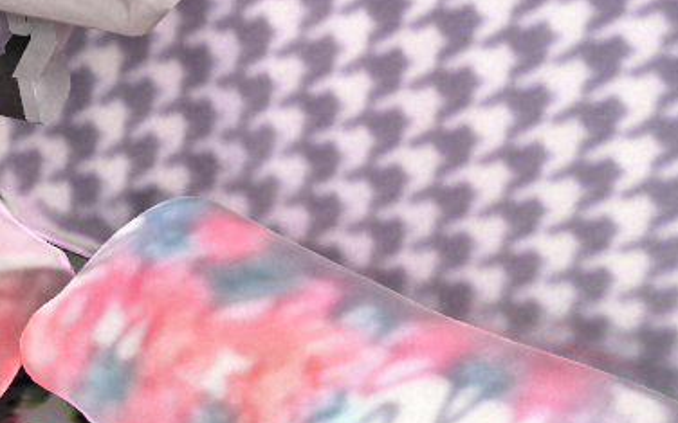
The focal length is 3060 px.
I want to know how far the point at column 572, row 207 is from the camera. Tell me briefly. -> Looks like 0.818 m.
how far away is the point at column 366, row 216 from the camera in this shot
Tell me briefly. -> Looks like 0.852 m.
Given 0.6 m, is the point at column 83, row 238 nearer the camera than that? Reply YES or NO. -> NO.
